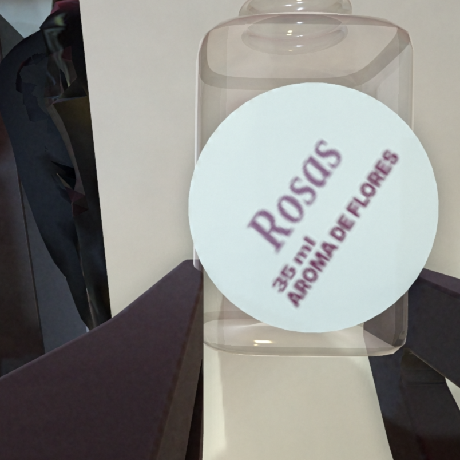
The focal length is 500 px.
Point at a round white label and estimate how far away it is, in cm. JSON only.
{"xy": [304, 198], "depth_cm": 6.0}
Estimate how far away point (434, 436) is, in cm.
6.1
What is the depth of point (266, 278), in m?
0.060
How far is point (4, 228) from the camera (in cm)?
66.9
